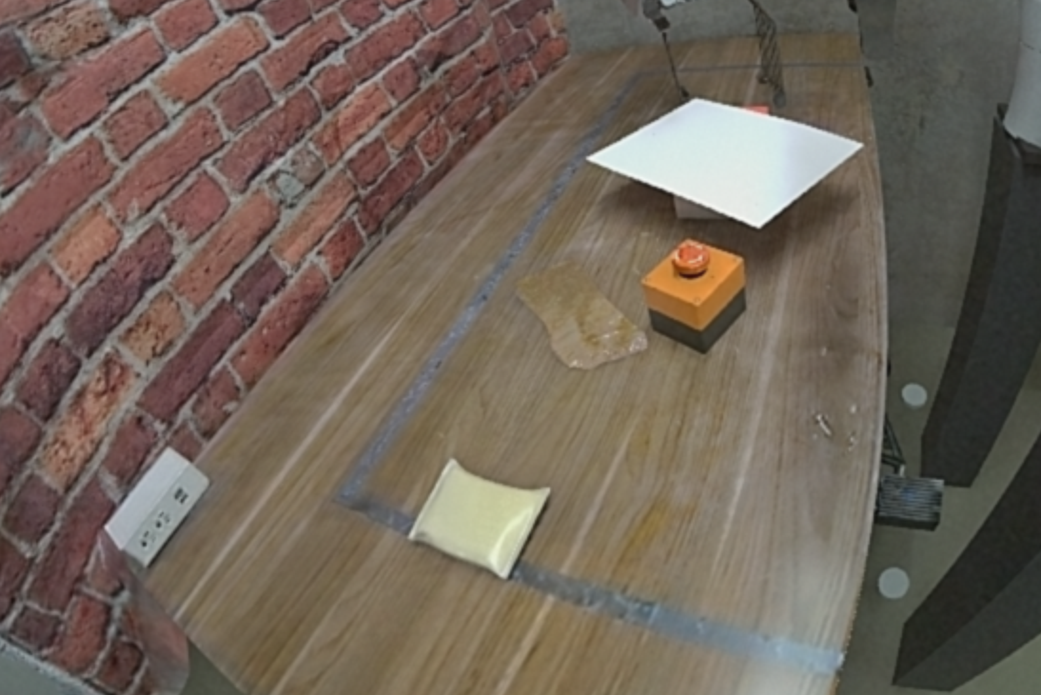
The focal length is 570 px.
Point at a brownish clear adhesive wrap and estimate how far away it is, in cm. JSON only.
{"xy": [558, 299], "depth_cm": 64.9}
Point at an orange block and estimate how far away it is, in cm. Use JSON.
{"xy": [686, 280], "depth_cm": 50.3}
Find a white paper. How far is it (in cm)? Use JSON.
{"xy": [707, 136], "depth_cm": 65.9}
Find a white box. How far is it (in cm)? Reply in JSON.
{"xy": [179, 486], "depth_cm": 56.6}
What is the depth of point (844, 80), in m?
0.842
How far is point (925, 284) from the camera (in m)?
1.302
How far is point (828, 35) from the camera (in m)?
1.029
